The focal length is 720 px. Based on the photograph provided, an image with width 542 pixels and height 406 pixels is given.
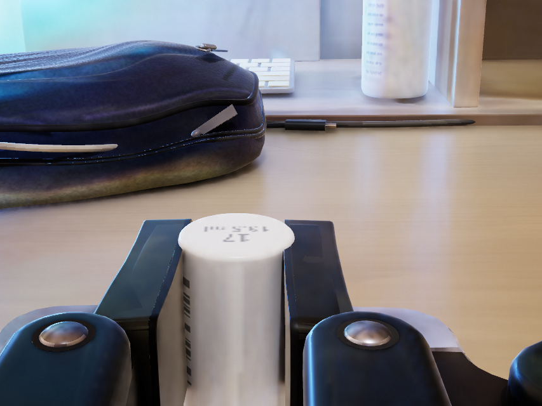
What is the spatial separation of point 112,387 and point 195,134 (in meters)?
0.314

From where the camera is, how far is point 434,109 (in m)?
0.509

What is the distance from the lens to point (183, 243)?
9.9 centimetres

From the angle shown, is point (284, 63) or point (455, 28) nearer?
point (455, 28)

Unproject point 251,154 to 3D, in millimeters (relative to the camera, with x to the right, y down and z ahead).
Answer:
(-11, -26, 391)

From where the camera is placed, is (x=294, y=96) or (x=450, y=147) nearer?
(x=450, y=147)

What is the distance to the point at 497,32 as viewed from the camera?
706 millimetres

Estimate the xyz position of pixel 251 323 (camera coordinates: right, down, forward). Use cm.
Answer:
(-0.3, 1.6, 9.8)

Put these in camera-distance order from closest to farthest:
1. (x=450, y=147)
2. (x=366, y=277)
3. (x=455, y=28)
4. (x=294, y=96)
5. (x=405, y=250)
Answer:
1. (x=366, y=277)
2. (x=405, y=250)
3. (x=450, y=147)
4. (x=455, y=28)
5. (x=294, y=96)

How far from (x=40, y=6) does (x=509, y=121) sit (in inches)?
18.57

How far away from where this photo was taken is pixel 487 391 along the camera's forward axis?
0.069 metres

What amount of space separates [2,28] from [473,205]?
0.584 metres

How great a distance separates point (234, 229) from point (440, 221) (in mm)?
232

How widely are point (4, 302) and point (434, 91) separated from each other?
41.0cm

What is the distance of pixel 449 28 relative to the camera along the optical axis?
0.524 meters

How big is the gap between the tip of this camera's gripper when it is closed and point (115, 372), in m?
0.052

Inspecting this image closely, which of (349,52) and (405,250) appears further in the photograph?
(349,52)

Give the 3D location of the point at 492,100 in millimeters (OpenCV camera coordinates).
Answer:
(165, -76, 533)

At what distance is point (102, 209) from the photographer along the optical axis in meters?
0.342

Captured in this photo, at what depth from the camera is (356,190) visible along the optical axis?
1.192ft

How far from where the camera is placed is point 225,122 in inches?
15.02

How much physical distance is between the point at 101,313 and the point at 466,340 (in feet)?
0.540

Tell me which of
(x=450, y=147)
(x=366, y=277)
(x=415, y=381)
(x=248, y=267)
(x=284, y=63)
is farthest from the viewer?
(x=284, y=63)

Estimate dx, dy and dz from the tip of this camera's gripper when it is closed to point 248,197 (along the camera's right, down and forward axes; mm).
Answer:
(-6, -15, 240)

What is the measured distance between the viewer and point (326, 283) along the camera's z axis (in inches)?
3.44

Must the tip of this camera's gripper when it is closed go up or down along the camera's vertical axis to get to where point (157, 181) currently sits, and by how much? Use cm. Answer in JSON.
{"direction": "up", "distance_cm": 2.3}

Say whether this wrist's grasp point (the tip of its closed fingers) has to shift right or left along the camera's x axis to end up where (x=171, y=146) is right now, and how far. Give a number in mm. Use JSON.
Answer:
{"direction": "left", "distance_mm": 45}
